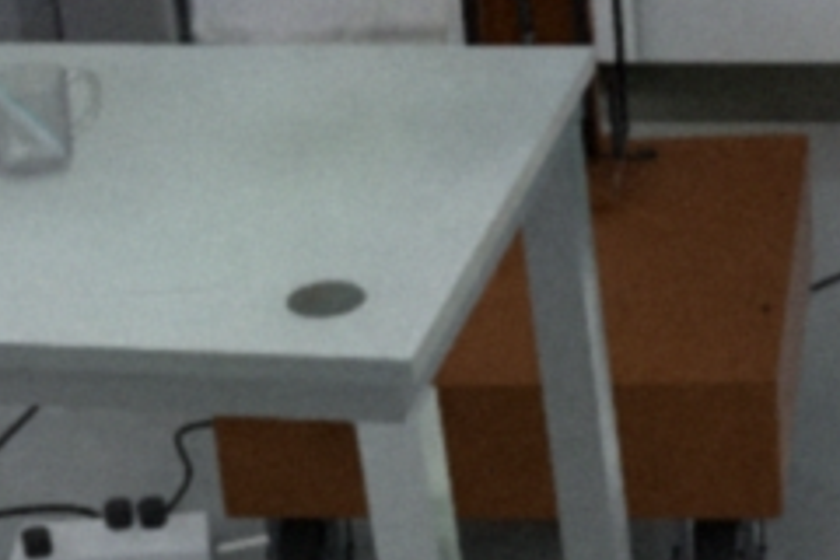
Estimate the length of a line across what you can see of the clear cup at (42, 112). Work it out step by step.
Physical size ~ 10.8 cm
Opposite edges: (29, 59), (59, 178)
Apparent size = sqrt((59 - 29)**2 + (178 - 59)**2) = 123 px
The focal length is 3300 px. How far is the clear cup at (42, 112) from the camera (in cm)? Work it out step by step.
Depth = focal length * physical size / apparent size = 3300 * 10.8 / 123 = 289.8 cm
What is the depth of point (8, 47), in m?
3.09
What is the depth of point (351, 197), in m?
2.67
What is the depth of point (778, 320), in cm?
336.4
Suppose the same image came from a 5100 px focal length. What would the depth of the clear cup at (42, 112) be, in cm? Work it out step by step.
Depth = focal length * physical size / apparent size = 5100 * 10.8 / 123 = 447.8 cm
